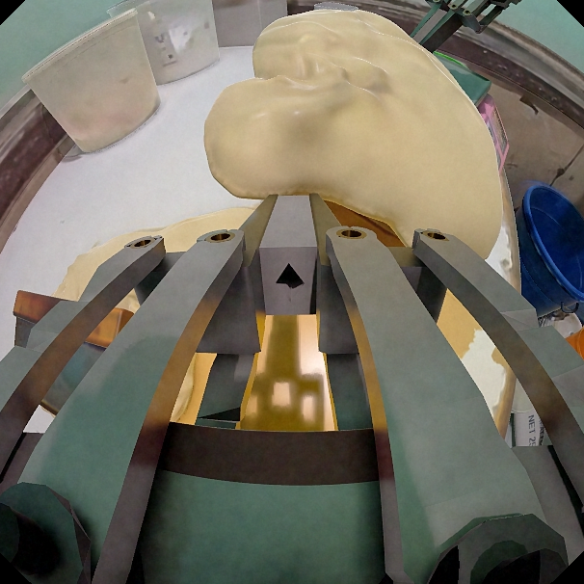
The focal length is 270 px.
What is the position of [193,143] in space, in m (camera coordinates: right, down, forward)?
(-0.162, -0.244, 0.377)

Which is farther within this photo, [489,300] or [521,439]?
[521,439]

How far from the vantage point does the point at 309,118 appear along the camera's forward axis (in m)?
0.097

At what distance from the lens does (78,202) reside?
13.93 inches

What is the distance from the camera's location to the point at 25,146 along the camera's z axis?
1.059ft

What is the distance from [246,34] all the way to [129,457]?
0.931m

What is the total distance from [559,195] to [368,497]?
1369 millimetres

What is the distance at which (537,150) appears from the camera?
63.3cm

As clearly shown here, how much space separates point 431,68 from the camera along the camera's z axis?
142 millimetres

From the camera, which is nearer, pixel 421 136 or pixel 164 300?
pixel 164 300

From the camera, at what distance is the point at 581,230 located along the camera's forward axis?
26.15 inches

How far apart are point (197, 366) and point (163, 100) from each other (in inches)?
22.97

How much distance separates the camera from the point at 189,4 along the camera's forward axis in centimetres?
32.0

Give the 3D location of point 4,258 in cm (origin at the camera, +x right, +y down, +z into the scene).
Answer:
(-60.1, -6.7, 33.1)

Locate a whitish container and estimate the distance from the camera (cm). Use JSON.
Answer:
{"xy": [85, 86], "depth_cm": 26.5}

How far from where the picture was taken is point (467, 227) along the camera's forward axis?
130 millimetres

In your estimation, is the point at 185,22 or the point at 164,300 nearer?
the point at 164,300

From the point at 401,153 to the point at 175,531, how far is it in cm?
14.6
